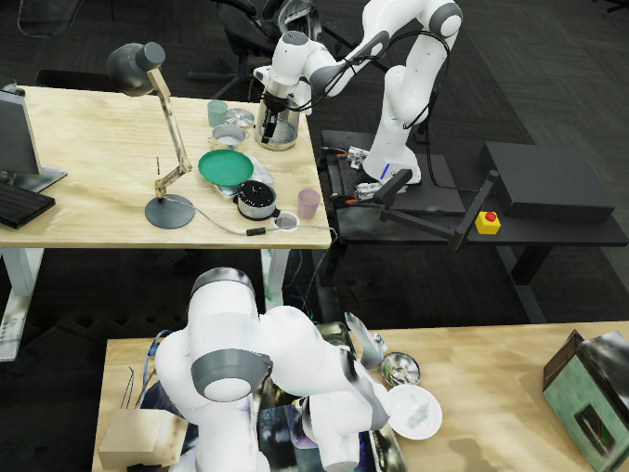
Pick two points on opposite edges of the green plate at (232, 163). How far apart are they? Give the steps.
Physical size ≈ 18.4 cm
Edge pixels: (197, 168), (253, 168)
Size in pixels = 253 - 197 = 56 px
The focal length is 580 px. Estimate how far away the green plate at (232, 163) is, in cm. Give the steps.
Distance = focal length * physical size / size in pixels = 580 * 18.4 / 56 = 190.6 cm
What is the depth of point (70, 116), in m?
2.053
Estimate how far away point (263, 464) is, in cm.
133.9
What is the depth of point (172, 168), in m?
1.969
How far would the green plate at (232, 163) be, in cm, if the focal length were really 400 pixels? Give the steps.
Distance = focal length * physical size / size in pixels = 400 * 18.4 / 56 = 131.4 cm
